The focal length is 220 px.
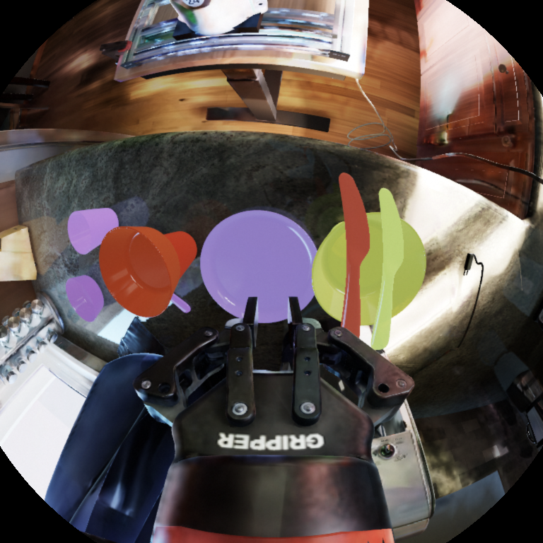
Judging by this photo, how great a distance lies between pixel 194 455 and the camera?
0.185 feet

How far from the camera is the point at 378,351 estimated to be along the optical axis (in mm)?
357

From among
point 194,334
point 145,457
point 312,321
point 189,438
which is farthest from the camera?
point 145,457

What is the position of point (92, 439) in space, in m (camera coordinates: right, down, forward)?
(-0.356, 0.334, 0.246)

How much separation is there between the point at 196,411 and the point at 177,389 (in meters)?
0.015

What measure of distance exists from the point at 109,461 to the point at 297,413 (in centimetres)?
47.7

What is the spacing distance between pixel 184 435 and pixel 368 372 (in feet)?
0.291

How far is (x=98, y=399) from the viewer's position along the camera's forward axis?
1.050ft

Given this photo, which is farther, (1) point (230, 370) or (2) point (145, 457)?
(2) point (145, 457)

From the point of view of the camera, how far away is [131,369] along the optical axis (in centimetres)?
40.2

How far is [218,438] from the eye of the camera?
65 millimetres

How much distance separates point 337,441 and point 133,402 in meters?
0.466

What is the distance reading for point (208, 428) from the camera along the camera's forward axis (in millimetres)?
68

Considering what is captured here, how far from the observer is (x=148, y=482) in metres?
0.245

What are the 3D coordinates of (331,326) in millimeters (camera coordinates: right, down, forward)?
(102, 93, 363)

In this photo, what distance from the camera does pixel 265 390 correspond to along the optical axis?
0.088 meters

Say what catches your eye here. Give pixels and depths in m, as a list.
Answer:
- purple container [81,290]: 0.432 m
- yellow-green utensil [392,241]: 0.179 m
- red-orange utensil [360,220]: 0.176 m
- purple cup [79,229]: 0.300 m
- orange bowl [143,289]: 0.286 m

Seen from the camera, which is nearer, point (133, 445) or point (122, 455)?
point (122, 455)
